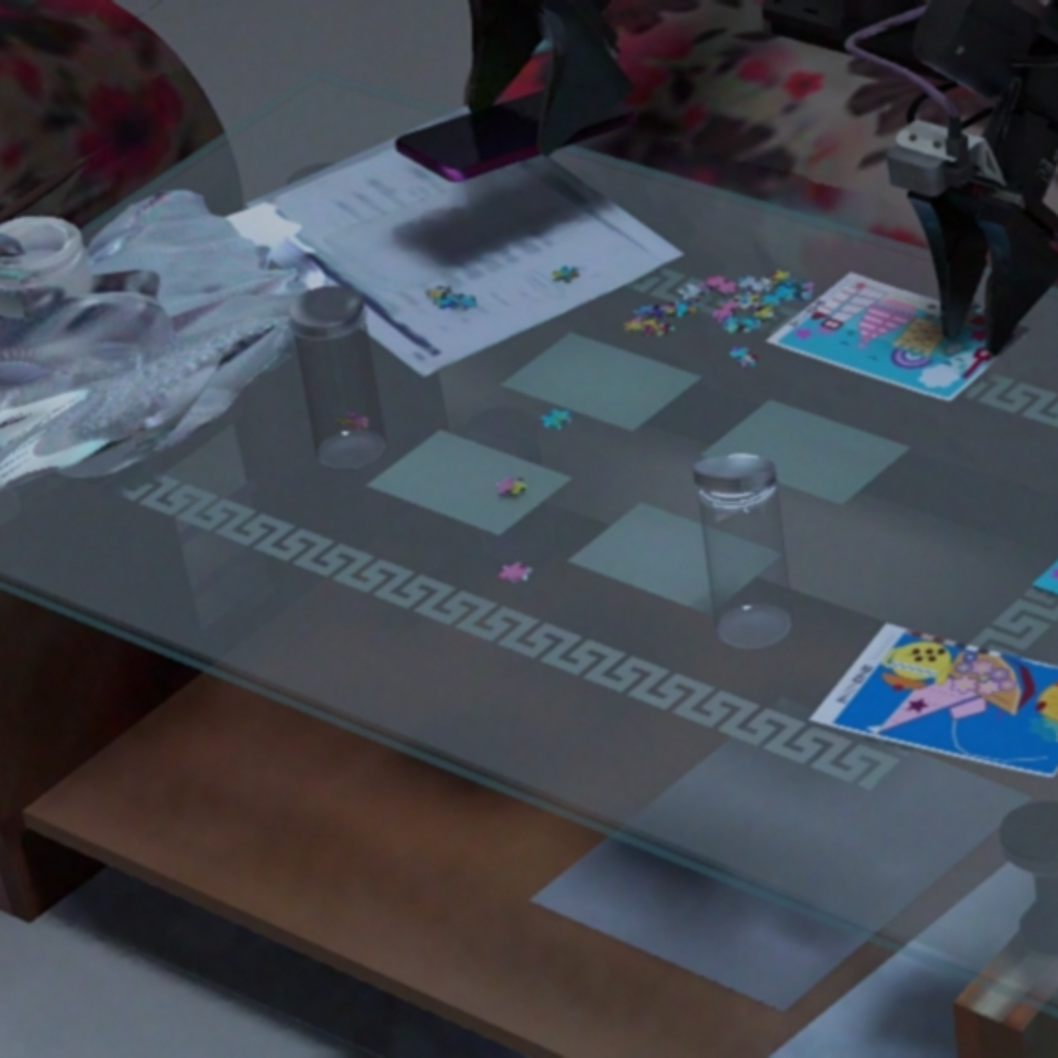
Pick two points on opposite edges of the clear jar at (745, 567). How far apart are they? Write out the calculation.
True span: about 5.1 cm
Edge pixels: (707, 572), (786, 563)
Span in the image = sqrt((786 - 707)^2 + (572 - 563)^2) = 80 px
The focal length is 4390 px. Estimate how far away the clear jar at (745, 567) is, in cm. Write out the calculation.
Depth = focal length * true span / span in the image = 4390 * 5.1 / 80 = 279.9 cm
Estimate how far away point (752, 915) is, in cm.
311.1
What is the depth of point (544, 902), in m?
3.150
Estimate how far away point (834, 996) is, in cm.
303.1
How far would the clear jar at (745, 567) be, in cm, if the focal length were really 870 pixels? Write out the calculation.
Depth = focal length * true span / span in the image = 870 * 5.1 / 80 = 55.5 cm
